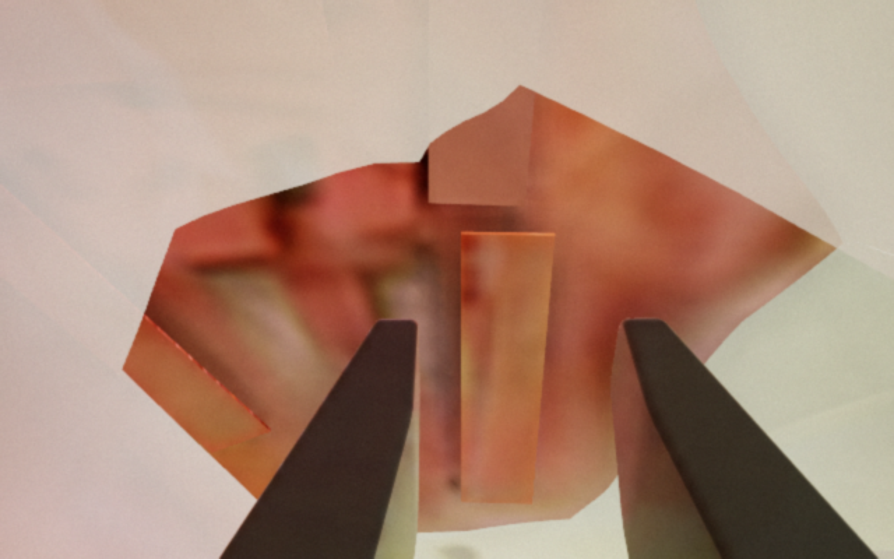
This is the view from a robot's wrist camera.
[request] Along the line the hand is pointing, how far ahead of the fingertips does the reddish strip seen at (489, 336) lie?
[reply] 1.1 cm
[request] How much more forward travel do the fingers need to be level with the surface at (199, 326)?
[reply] 1.7 cm
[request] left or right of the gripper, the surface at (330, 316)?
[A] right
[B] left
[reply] [B]
